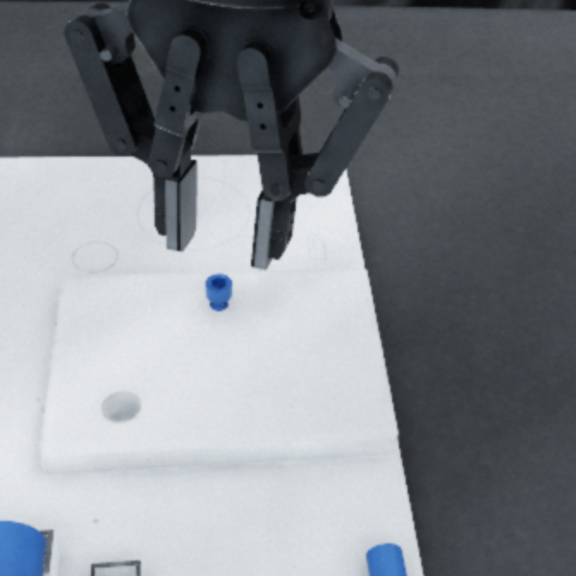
At what distance from the camera does the surface at (274, 281) appear?
Answer:
483 mm
Do you think the surface at (539, 269) or the surface at (258, 551) is closer to the camera?
Answer:
the surface at (258, 551)
depth of the surface at (458, 497)
Answer:
421 mm
